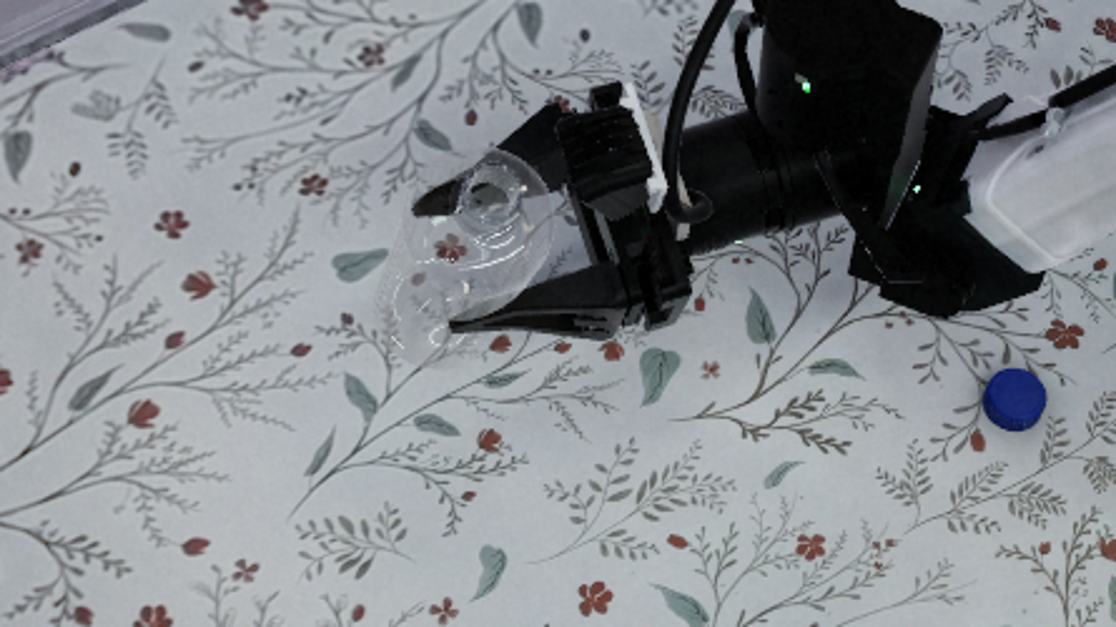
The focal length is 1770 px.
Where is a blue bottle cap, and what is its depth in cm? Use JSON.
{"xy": [1009, 410], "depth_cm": 86.0}
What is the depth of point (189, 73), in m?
0.954
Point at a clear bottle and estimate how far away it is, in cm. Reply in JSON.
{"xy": [430, 257], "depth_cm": 72.0}
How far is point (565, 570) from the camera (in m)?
0.816
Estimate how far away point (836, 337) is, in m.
0.890
